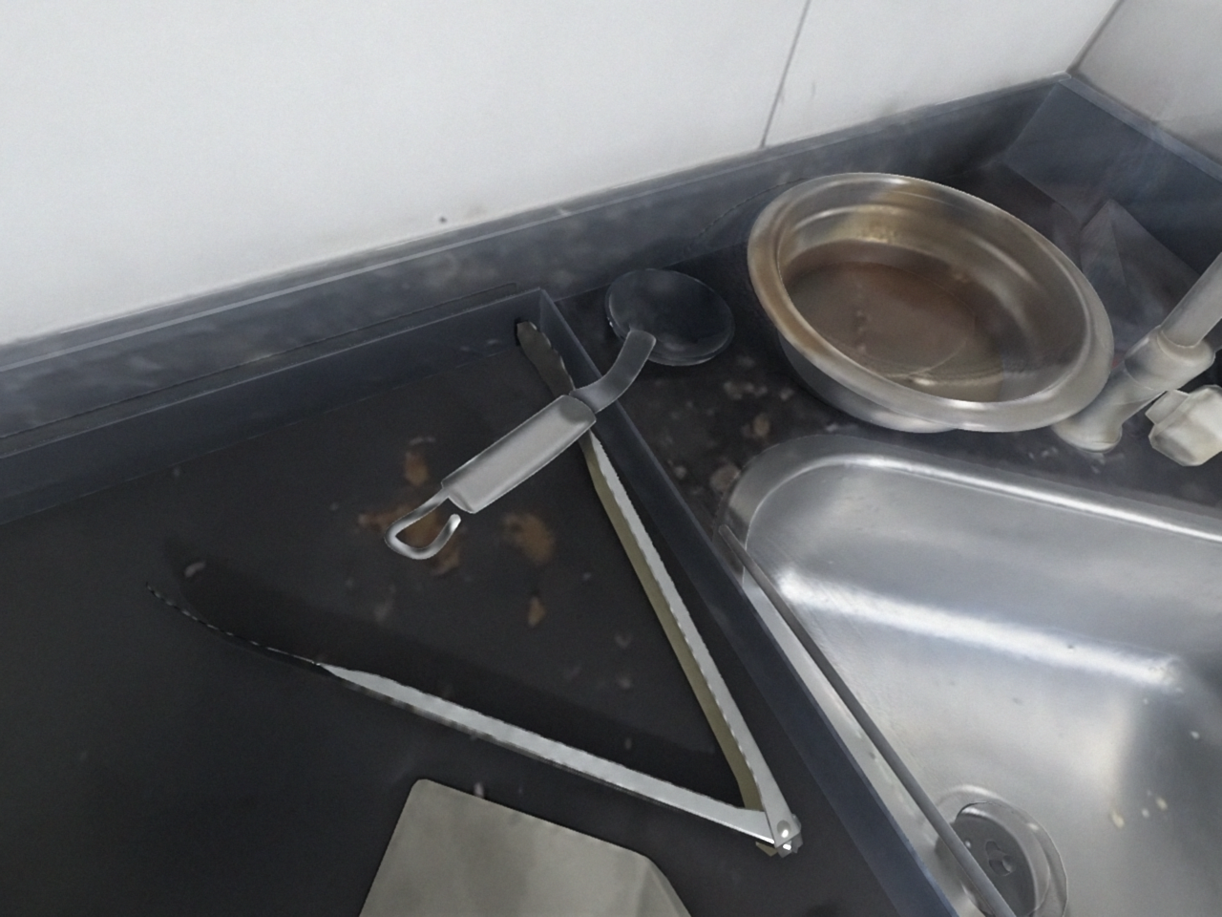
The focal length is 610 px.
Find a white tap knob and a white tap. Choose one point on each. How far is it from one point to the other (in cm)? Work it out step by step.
White tap knob: at (1199, 414), depth ~ 35.0 cm
White tap: at (1101, 422), depth ~ 40.5 cm
Difference across the image ~ 1.2 cm
Depth difference = 40.5 - 35.0 = 5.5 cm
Distance = sqrt(difference across the image**2 + depth difference**2) = sqrt(1.2**2 + 5.5**2) = 5.6 cm
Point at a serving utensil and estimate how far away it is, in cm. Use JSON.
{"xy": [683, 310], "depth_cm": 44.6}
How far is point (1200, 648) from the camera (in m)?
0.485
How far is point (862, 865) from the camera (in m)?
0.261
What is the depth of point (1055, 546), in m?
0.422
